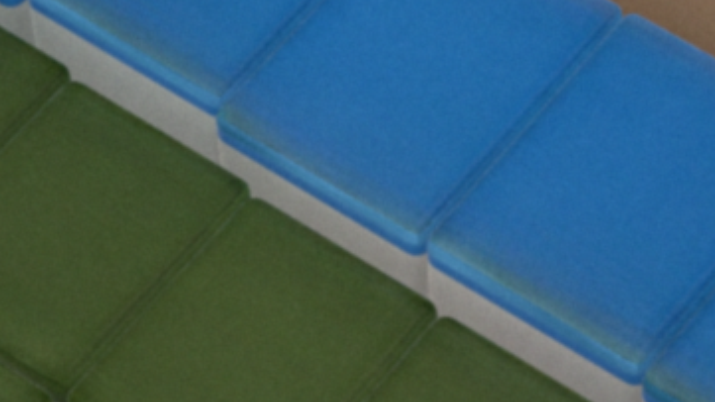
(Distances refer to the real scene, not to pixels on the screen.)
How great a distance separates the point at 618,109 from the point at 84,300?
6.8 cm

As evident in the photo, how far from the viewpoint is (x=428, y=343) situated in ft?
1.66

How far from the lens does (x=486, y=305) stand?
1.685 feet

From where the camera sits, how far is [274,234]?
1.696ft

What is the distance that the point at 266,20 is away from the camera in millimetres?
531

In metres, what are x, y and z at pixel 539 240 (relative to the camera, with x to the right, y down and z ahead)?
(0.021, 0.005, 0.511)

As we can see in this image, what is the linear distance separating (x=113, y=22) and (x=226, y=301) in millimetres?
42

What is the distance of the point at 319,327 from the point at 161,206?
0.085 ft

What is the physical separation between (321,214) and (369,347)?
0.91 inches

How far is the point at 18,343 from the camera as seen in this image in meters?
0.51

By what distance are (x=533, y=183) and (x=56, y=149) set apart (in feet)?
0.19

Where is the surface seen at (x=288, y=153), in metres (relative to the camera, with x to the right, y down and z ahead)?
(-0.008, -0.006, 0.520)

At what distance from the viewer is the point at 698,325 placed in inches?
19.82

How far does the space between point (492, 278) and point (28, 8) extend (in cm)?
7.3

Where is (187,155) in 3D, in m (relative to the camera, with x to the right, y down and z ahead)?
(-0.020, -0.005, 0.524)

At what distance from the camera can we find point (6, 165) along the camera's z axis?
52.4cm

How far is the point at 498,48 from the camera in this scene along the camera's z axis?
52.7cm

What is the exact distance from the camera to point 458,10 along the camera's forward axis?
1.742ft
